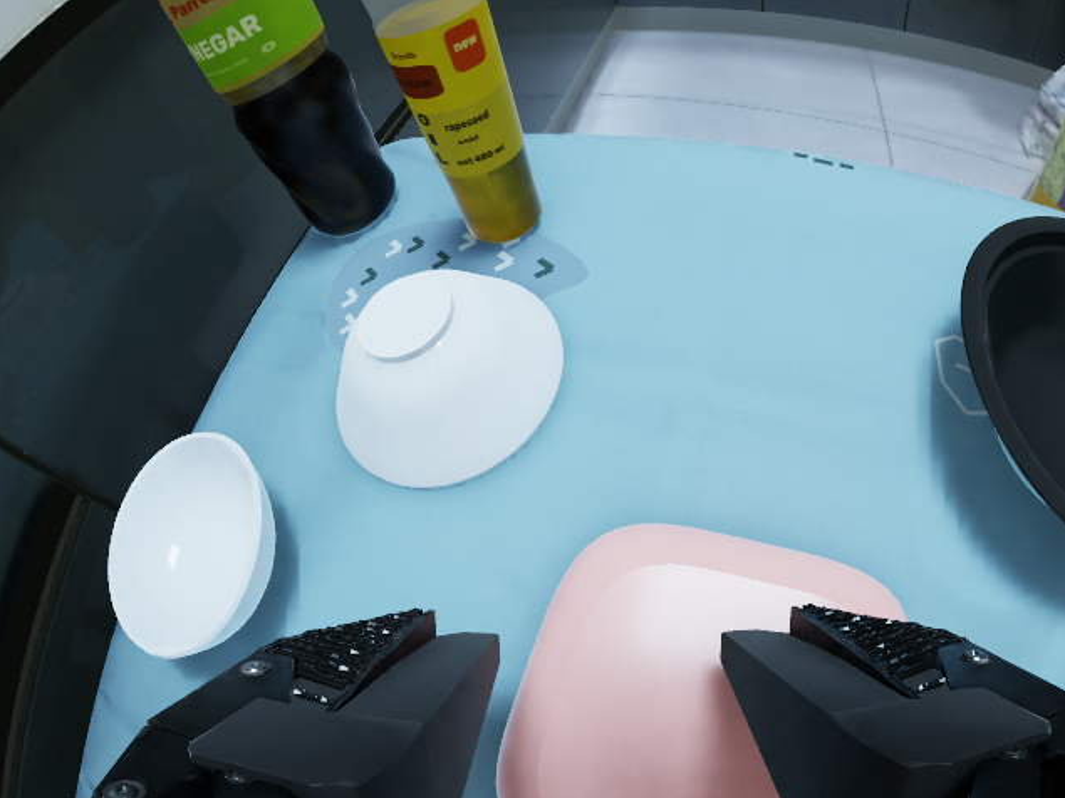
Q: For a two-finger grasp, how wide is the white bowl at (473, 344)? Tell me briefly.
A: Just about 3.5 inches.
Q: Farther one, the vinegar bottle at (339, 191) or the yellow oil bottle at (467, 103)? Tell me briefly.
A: The farther one is the vinegar bottle.
